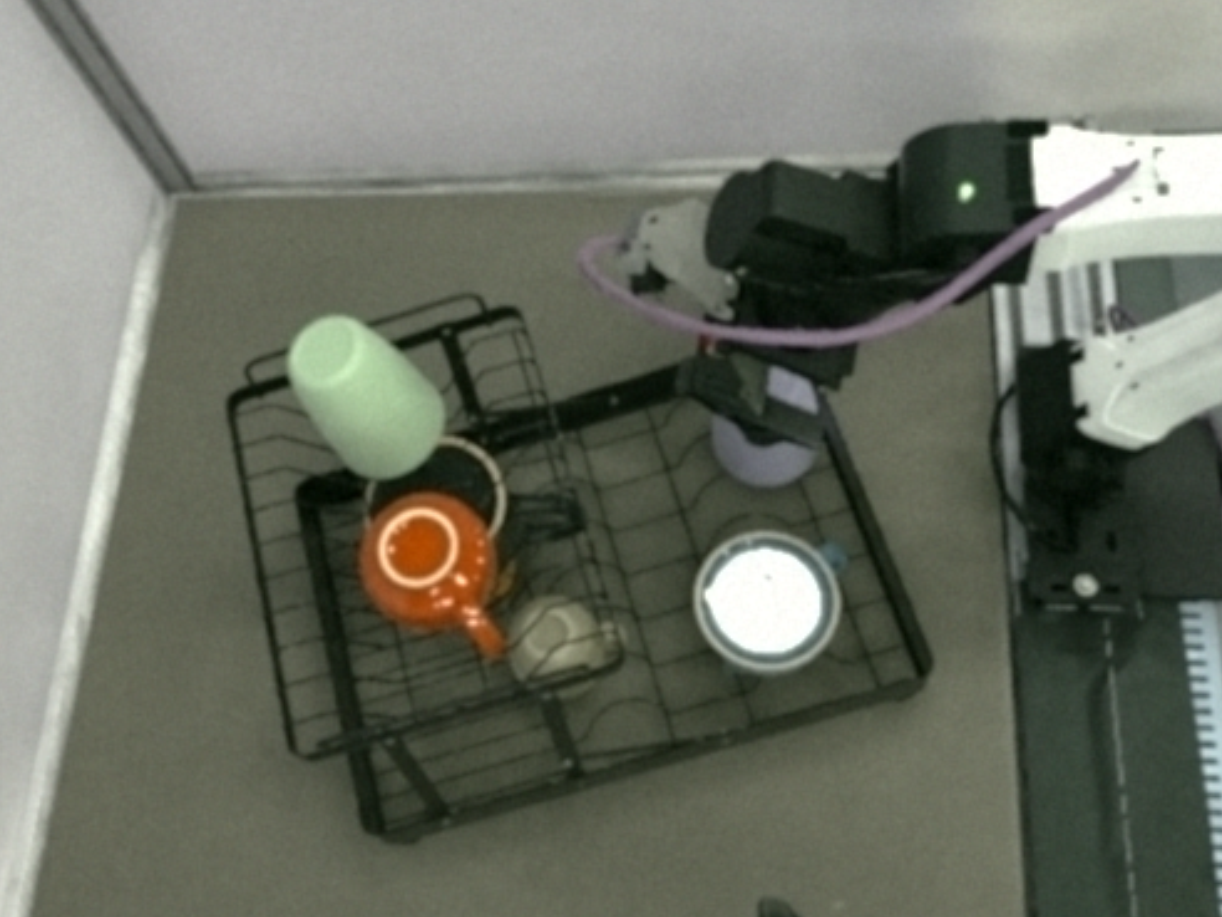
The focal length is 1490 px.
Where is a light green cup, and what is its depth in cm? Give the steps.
Position in the image: (408, 421)
Opposite edges: (298, 334), (423, 459)
Span in pixels = sqrt((423 - 298)**2 + (459 - 334)**2) = 177 px
True span ~ 12.1 cm
Distance = focal length * true span / span in pixels = 1490 * 12.1 / 177 = 101.9 cm
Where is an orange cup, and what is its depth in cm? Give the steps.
Position in the image: (420, 555)
Opposite edges: (420, 494), (436, 633)
Span in pixels = sqrt((436 - 420)**2 + (633 - 494)**2) = 140 px
True span ~ 8.5 cm
Distance = focal length * true span / span in pixels = 1490 * 8.5 / 140 = 90.5 cm
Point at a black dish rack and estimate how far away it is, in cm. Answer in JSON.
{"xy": [493, 431], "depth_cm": 114.6}
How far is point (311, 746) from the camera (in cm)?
112.8
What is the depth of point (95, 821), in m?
1.136
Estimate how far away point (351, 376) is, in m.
0.921
